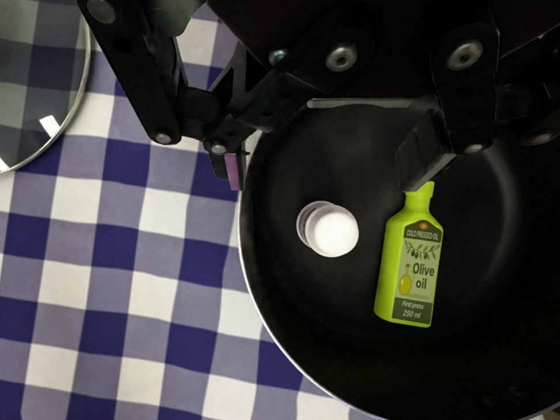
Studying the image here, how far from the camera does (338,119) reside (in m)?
0.295

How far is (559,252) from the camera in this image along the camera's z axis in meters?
0.264

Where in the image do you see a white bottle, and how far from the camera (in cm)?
[337, 240], 23.0 cm

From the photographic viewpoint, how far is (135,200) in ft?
0.966

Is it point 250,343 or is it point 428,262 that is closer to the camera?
point 428,262

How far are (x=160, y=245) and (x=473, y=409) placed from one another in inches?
10.29

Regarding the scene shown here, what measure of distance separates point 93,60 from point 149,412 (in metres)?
0.340

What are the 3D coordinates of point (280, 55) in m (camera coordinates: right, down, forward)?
(0.000, -0.039, 0.079)

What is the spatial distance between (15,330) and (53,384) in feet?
0.211

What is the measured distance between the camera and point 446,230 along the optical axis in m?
0.303

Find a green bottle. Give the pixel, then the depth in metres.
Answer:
(400, 287), 0.274 metres

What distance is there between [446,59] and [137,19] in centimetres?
6.7

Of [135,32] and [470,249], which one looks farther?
[470,249]

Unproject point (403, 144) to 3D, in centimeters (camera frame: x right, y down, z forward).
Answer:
(5.7, -3.1, 15.6)

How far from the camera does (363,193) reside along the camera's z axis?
29.9 centimetres

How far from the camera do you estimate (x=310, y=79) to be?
0.247 feet

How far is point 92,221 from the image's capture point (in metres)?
0.294

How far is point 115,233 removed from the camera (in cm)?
29.5

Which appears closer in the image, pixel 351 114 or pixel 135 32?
pixel 135 32
